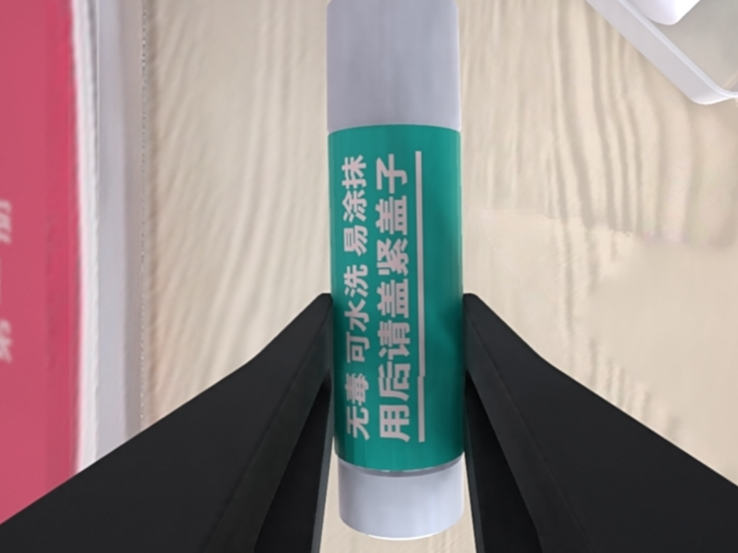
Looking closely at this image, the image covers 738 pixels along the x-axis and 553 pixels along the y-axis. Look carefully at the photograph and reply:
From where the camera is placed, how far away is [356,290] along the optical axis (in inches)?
4.10

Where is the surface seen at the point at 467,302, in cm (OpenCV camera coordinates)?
(1.8, 0.5, 10.6)

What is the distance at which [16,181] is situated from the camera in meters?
0.165

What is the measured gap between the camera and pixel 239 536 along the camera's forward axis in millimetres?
56

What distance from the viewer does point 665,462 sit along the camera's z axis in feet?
0.185

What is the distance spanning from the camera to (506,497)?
96 millimetres

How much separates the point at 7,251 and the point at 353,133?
0.385 feet

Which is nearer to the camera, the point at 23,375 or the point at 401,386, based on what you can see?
the point at 401,386

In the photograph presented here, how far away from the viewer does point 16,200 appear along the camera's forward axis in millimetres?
166

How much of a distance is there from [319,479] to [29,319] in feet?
0.363

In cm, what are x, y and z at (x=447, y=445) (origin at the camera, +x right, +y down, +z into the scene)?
(1.4, 3.0, 10.6)

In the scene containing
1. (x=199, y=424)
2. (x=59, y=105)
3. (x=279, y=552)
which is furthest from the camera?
(x=59, y=105)

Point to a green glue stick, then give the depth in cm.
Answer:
(383, 176), 10.1 cm

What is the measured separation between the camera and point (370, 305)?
0.103m

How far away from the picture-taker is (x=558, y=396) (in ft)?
0.230

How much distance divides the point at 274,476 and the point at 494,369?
0.031 metres

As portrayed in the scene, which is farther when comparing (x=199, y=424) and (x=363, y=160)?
(x=363, y=160)

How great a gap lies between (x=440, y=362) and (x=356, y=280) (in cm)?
2.1
